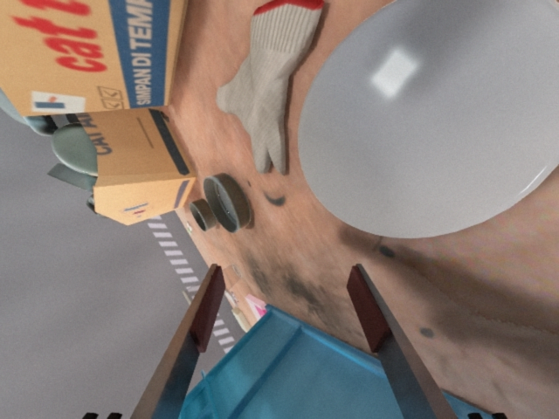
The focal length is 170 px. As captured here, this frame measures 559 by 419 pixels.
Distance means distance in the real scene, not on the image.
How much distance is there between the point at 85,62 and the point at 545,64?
1.274ft

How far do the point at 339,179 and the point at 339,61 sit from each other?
0.064 meters

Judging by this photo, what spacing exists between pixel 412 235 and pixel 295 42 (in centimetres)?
15.2

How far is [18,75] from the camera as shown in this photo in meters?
0.198

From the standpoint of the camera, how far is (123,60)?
0.750ft

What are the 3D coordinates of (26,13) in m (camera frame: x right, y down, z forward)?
(-0.228, -0.177, 0.152)

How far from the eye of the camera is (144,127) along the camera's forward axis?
1.247 feet

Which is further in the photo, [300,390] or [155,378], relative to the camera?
[300,390]

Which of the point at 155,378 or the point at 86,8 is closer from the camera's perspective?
the point at 155,378

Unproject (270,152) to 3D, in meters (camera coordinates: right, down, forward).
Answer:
(-0.010, -0.063, 0.185)

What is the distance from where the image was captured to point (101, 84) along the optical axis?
24.9cm

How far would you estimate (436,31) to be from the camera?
63 mm

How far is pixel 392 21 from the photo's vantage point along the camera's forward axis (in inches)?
2.74

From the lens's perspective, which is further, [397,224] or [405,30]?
[397,224]

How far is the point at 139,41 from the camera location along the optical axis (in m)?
0.213

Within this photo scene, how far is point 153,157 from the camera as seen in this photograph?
0.379m

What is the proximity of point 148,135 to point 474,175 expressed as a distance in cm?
51.3

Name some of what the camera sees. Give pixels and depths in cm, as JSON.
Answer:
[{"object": "large open grey cap", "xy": [230, 198], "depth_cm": 27.7}, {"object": "round cap", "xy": [75, 142], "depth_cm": 30.6}, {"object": "white glove", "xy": [286, 23], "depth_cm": 12.1}, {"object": "cardboard box", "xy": [128, 191], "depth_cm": 37.0}]
